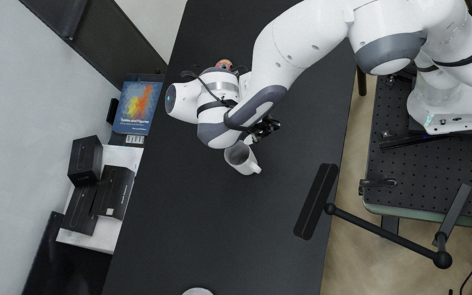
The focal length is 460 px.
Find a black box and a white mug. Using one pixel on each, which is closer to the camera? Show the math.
Black box: pixel (84, 170), depth ≈ 178.2 cm
White mug: pixel (245, 156), depth ≈ 154.6 cm
Depths: 154.6 < 178.2
Closer to the camera: white mug
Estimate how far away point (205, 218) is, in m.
1.52
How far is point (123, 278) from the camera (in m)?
1.53
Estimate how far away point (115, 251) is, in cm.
156.9
